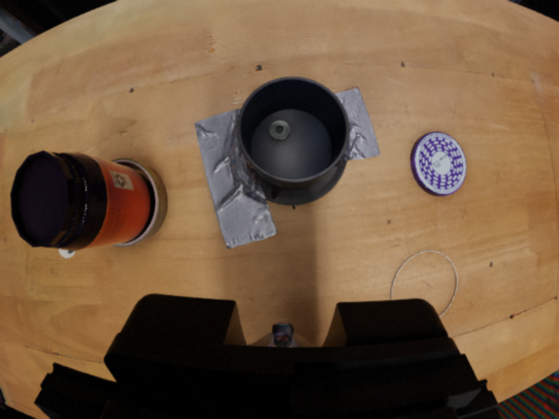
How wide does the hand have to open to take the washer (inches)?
0.8
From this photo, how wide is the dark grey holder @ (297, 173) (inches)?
3.1
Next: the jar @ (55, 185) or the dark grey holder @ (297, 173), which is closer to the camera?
jar
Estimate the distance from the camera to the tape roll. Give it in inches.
9.8
